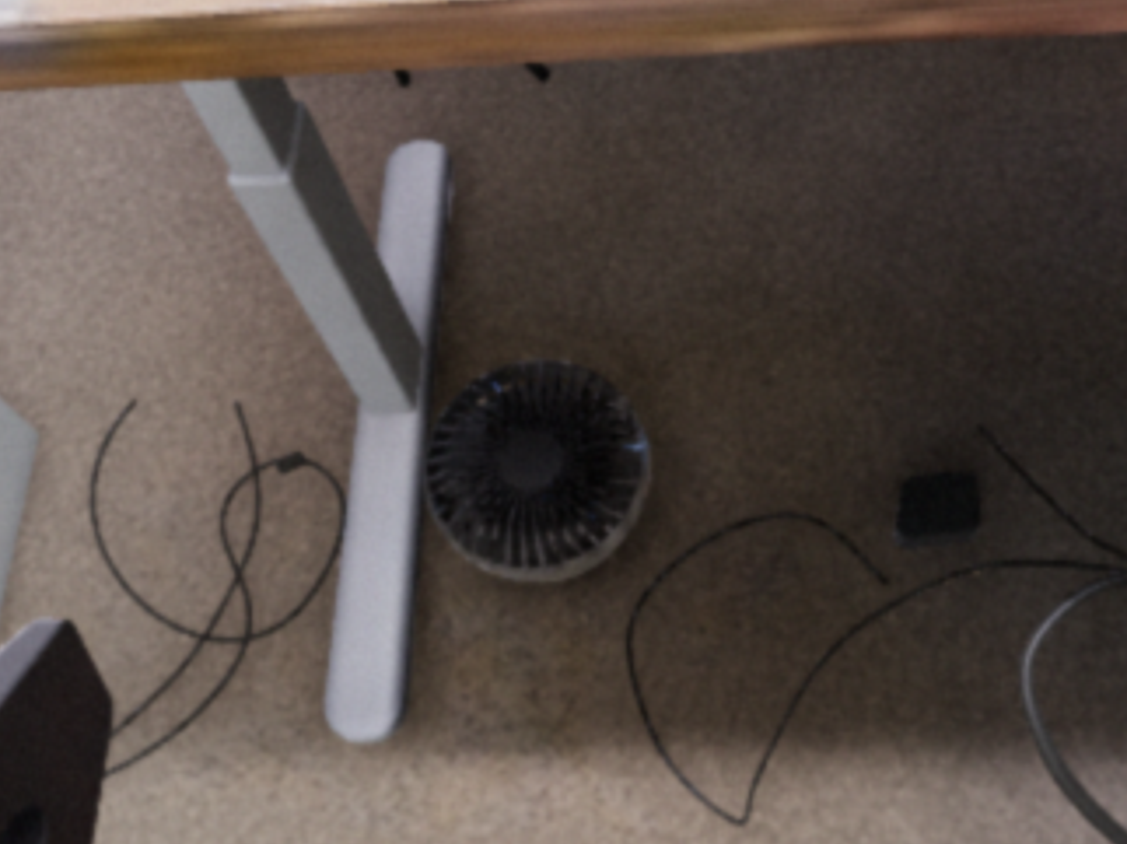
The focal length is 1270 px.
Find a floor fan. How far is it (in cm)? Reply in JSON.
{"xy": [523, 516], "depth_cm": 112.9}
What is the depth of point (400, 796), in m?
1.106
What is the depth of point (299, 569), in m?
1.219
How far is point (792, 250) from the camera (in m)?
1.328
